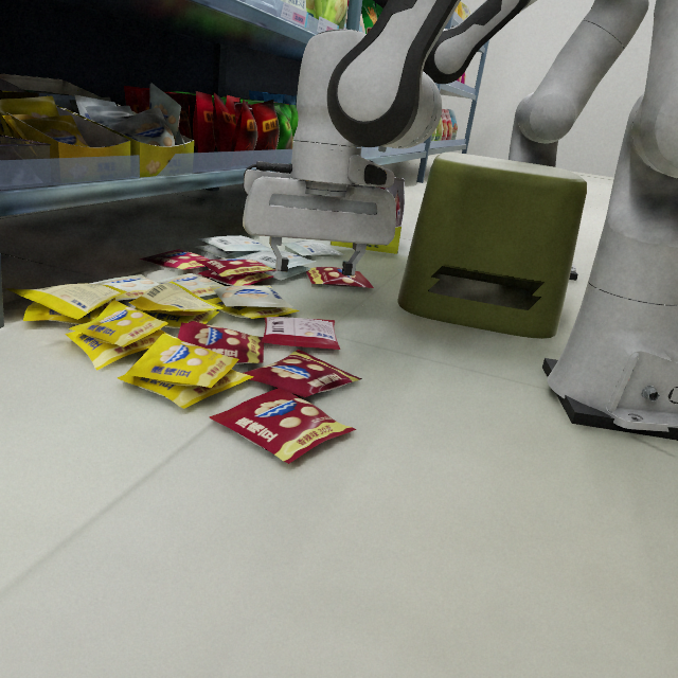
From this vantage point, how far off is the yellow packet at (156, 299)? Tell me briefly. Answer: Approximately 0.874 m.
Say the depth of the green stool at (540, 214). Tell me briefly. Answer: Looks like 0.958 m.
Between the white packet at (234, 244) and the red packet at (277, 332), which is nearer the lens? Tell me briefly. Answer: The red packet, I think.
